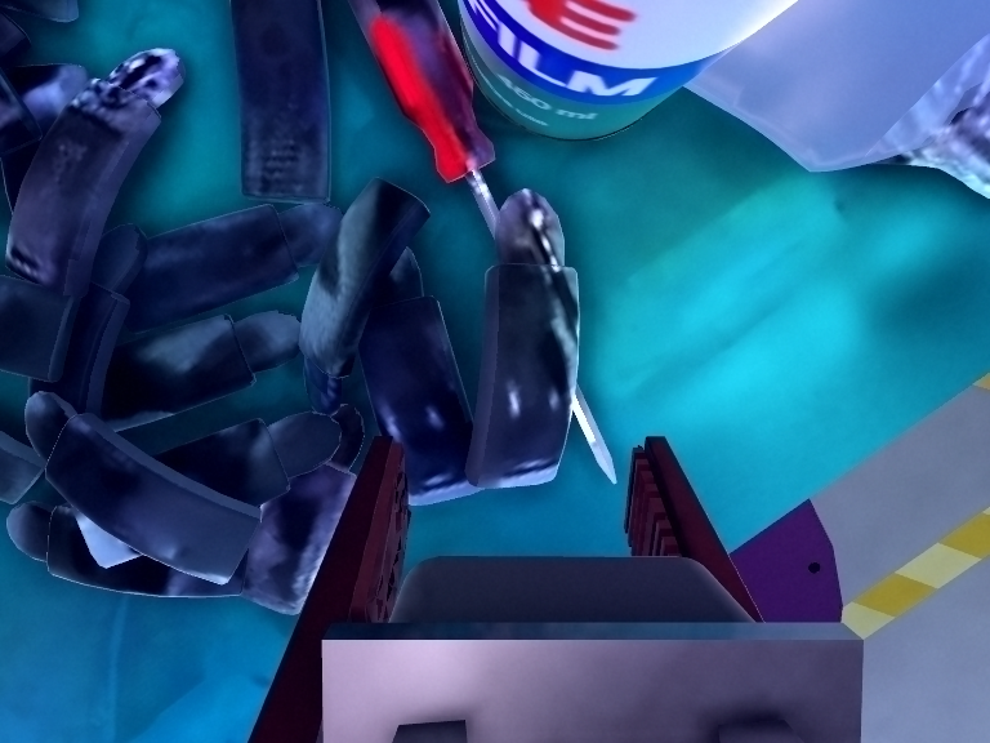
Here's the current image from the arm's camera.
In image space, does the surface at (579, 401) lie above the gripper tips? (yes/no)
yes
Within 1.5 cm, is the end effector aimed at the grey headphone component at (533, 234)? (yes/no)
no
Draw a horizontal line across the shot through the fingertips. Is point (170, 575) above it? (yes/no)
no
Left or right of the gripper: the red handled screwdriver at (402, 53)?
left
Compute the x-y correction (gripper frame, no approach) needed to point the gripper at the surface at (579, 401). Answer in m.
0.021 m to the right / 0.019 m down
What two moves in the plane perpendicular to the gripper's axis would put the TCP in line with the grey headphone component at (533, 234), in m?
0.006 m to the right / 0.032 m up
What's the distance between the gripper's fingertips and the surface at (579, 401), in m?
0.074 m
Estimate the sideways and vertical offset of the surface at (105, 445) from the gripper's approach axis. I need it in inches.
4.2 in to the left / 0.6 in down
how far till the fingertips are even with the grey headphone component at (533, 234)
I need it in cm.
7.5 cm
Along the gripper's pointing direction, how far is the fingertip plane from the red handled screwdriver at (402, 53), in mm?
81 mm
